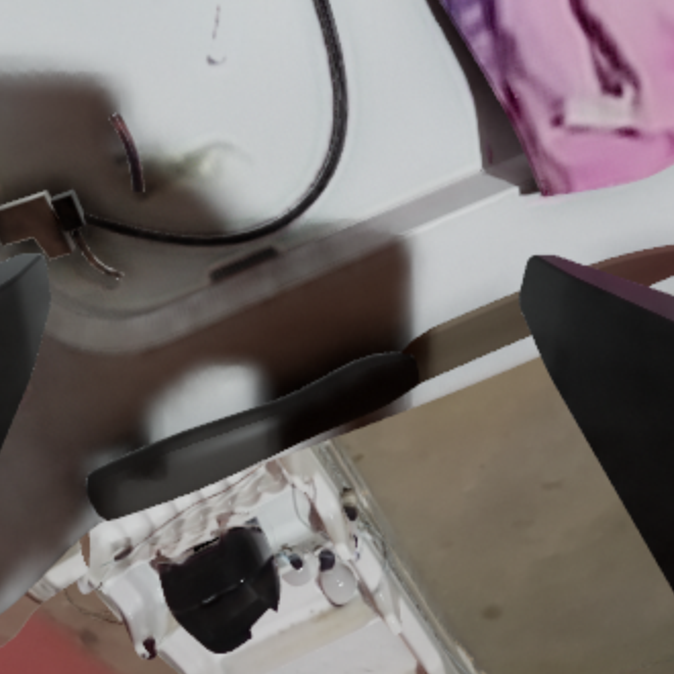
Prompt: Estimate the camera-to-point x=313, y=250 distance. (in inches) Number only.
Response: 7.5

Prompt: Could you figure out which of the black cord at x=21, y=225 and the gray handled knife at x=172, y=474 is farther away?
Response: gray handled knife

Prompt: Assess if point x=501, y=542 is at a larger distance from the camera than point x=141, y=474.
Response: yep

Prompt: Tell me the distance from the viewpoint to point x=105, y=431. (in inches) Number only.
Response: 7.3

